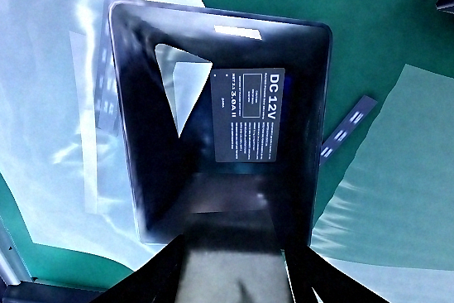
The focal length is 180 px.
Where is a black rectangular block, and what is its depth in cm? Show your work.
Location: (246, 103)
Edge pixels: (247, 68), (247, 162)
Size in the image = 162 − 68 = 94 px
True size ≈ 6.9 cm
Distance = focal length × true size / size in the image = 180 × 6.9 / 94 = 13.2 cm
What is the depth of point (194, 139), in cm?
15.8
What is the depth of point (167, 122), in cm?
13.4
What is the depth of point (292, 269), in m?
0.090
